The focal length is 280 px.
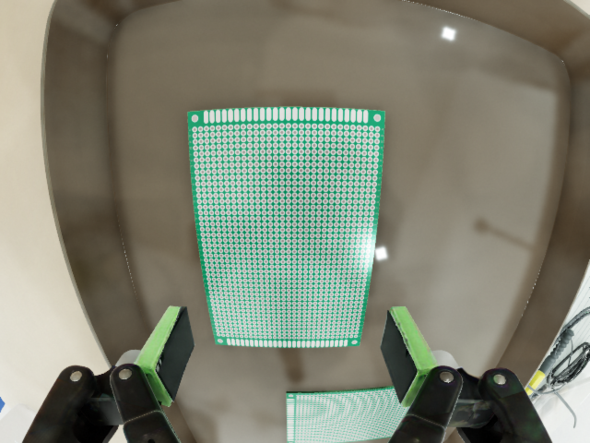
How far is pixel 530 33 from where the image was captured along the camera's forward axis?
0.279 ft

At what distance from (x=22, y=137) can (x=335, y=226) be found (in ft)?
0.616

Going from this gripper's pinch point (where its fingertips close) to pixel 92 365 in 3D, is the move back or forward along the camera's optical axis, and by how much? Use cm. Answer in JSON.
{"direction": "forward", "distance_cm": 3.9}

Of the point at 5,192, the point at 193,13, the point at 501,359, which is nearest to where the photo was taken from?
the point at 193,13

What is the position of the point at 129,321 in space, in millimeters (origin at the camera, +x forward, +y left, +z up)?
(134, 93, -56)

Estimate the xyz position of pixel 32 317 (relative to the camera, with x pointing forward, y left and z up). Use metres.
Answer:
(0.154, 0.218, -0.080)

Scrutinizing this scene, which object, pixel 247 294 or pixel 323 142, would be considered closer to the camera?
pixel 323 142

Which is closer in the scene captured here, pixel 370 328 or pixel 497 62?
pixel 497 62

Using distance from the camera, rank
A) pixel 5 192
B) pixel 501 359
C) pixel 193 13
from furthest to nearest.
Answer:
pixel 501 359, pixel 5 192, pixel 193 13

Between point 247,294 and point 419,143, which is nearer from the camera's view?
point 419,143

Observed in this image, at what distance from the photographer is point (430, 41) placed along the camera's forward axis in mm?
95

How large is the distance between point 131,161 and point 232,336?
102mm

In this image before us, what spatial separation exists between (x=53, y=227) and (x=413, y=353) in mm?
194

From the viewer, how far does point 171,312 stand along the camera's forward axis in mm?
106

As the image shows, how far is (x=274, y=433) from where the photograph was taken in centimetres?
18.1

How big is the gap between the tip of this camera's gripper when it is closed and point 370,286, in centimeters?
4.2

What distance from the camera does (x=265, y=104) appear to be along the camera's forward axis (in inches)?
4.16

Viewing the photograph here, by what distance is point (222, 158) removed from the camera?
0.111m

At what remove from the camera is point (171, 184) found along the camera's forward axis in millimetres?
116

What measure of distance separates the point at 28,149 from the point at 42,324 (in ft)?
0.465

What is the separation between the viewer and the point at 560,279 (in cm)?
12.0

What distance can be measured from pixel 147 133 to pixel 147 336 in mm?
117

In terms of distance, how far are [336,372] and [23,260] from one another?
229 millimetres

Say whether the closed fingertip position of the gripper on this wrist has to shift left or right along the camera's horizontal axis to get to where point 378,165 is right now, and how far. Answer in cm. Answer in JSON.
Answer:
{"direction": "right", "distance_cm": 3.8}

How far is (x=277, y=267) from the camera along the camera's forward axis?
0.417 ft

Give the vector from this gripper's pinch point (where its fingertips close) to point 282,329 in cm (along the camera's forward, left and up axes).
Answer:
(1.2, 0.3, -1.4)

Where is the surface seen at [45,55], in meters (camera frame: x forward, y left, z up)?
(0.070, 0.102, 0.068)
